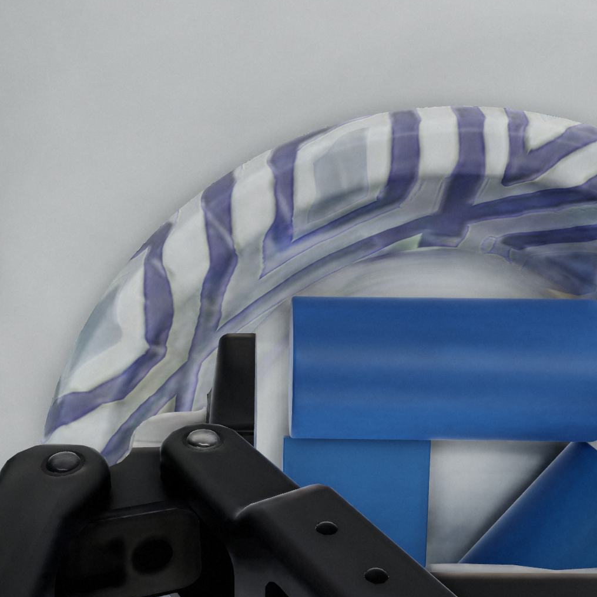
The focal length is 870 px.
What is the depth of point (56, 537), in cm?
10.2
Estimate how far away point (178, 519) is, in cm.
11.6
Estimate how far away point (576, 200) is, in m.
0.150
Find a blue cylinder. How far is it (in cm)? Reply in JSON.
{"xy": [572, 385], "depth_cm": 15.9}
